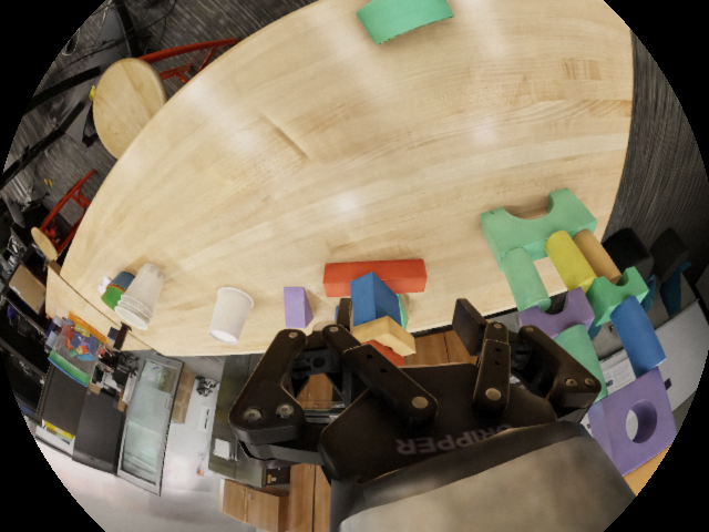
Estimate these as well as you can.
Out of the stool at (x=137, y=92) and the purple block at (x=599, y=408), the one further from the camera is the stool.
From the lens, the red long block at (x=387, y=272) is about 36.0 centimeters away.
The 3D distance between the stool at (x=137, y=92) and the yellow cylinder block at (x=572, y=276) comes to 92.5 centimeters.
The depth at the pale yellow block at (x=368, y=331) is 28.0 centimeters.
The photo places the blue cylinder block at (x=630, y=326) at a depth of 12.5 centimeters.
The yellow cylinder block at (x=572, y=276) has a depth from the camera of 19.1 centimeters.
